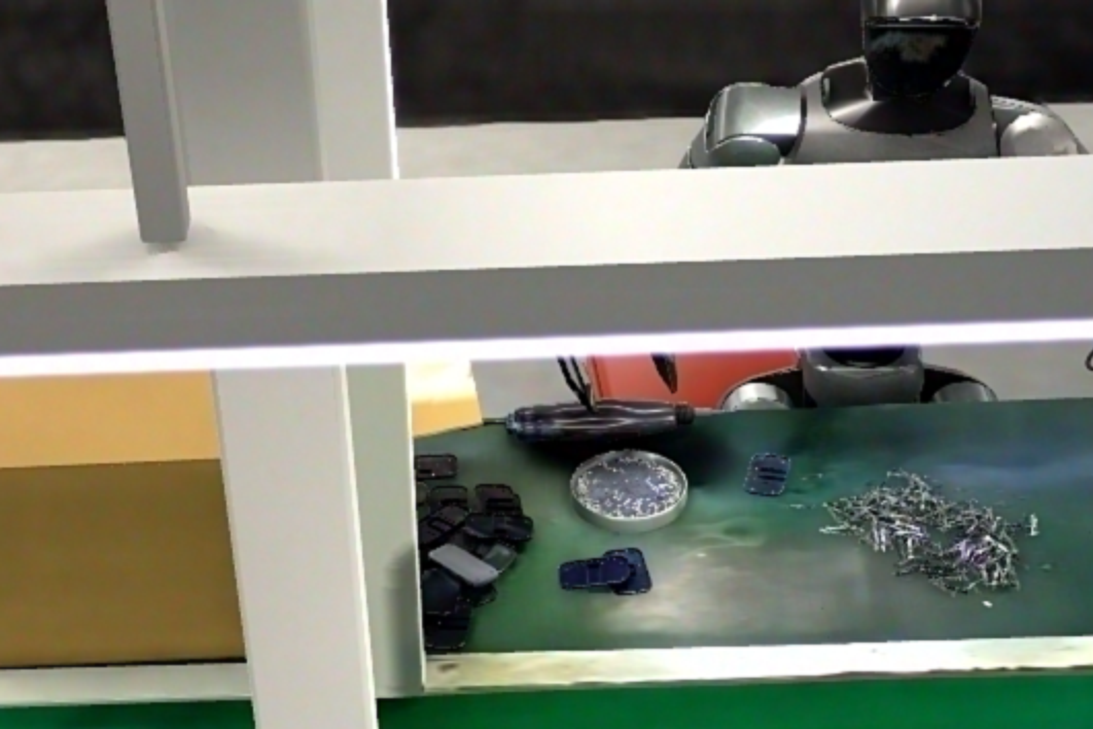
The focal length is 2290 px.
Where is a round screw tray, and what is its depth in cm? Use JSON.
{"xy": [628, 522], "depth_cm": 230.4}
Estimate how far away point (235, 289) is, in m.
0.963
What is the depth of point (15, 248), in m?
0.986
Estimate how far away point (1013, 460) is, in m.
2.389
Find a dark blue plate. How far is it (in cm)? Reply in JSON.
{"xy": [616, 565], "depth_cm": 225.5}
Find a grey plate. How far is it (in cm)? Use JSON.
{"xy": [451, 557], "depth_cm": 226.0}
